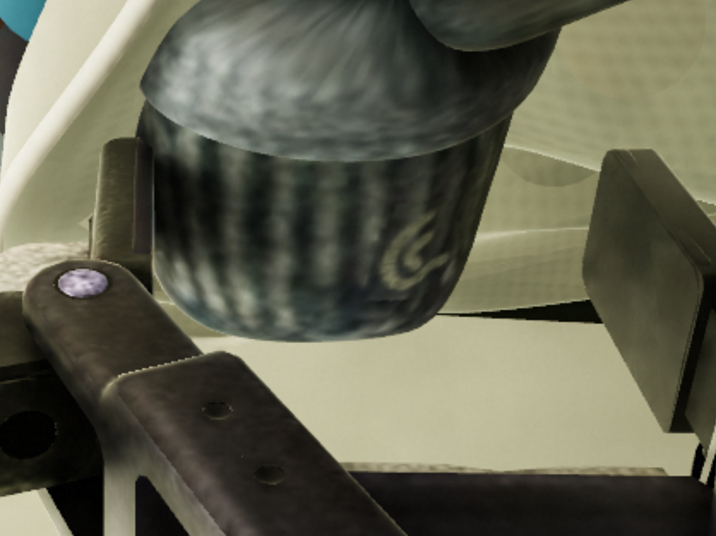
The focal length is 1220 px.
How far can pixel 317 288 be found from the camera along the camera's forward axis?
17.1cm

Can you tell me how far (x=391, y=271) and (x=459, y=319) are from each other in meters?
0.215

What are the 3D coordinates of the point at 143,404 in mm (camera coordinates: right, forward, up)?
(-17, 98, -11)

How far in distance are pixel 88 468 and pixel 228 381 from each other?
0.106 ft

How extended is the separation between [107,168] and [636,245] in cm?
6.8

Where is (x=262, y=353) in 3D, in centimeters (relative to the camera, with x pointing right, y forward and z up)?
(-2.9, 36.8, -2.6)

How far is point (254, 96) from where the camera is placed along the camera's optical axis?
0.141 metres

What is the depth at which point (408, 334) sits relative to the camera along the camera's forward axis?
37.9cm

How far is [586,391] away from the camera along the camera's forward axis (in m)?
0.382

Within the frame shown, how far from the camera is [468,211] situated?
17.4 cm

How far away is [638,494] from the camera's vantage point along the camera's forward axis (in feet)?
0.345

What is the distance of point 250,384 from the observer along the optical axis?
102mm

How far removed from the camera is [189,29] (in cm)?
13.8

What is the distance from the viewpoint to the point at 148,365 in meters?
0.109

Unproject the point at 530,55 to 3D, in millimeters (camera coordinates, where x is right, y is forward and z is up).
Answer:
(20, 150, 25)
